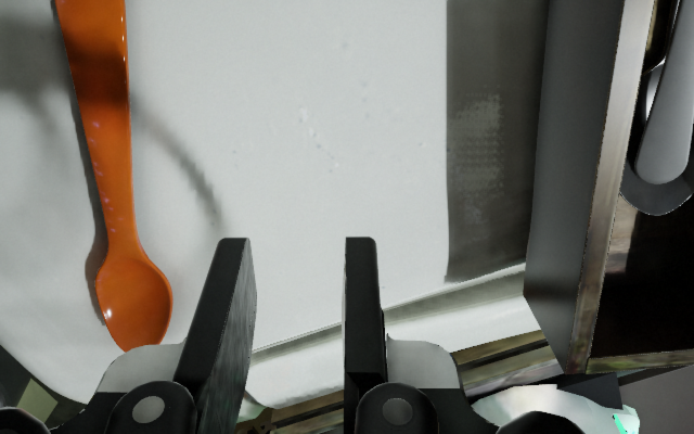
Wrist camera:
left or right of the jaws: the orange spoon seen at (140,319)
Left.

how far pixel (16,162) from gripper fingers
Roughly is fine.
Approximately 6 inches.

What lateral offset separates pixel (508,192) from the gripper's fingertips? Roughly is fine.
Right 3 inches.

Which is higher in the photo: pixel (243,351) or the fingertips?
The fingertips are higher in the photo.

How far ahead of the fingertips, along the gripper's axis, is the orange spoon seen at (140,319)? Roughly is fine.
Approximately 3 inches.

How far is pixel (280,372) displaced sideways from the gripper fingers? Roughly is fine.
Left 1 inch.

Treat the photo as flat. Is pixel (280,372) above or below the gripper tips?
In the photo, pixel (280,372) is below the gripper tips.

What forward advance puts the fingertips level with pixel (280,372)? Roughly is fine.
Approximately 4 inches.

